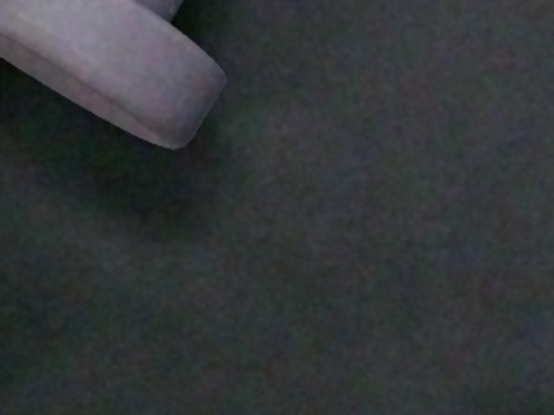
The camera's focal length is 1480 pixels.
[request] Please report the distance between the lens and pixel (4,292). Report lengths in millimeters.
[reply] 197 millimeters.
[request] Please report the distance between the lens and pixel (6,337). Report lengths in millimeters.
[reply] 198 millimeters.
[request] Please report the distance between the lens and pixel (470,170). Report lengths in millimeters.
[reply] 191 millimeters.
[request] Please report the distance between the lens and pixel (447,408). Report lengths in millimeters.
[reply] 195 millimeters.
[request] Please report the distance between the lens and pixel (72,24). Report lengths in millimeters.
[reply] 157 millimeters.
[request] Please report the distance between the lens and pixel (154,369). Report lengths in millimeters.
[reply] 197 millimeters.
